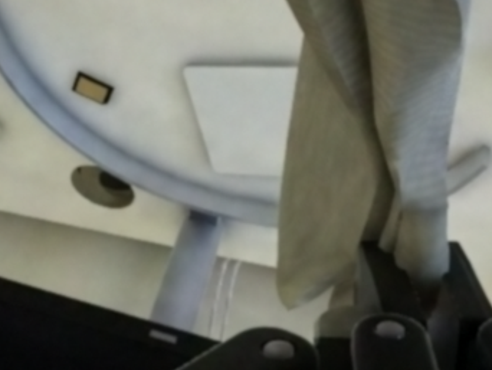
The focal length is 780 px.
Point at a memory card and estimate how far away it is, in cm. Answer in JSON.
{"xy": [84, 87], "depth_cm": 65.0}
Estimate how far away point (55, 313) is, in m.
0.534
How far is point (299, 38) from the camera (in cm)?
56.2
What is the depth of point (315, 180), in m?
0.194
